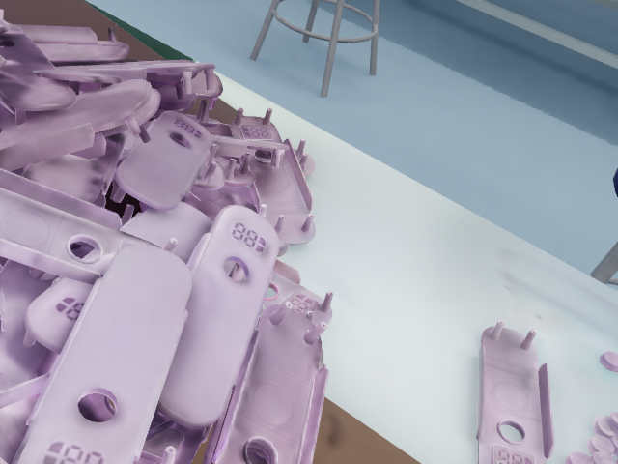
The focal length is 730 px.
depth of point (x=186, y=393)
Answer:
22.4 cm from the camera.
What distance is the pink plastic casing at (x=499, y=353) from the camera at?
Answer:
I'd say 33.9 cm.
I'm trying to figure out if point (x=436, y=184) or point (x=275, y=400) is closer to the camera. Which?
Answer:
Looks like point (x=275, y=400).
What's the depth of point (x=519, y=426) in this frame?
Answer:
Estimated at 30.5 cm.
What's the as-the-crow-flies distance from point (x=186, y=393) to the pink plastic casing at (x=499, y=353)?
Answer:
Roughly 17.1 cm.
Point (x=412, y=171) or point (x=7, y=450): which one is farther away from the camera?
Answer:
It would be point (x=412, y=171).
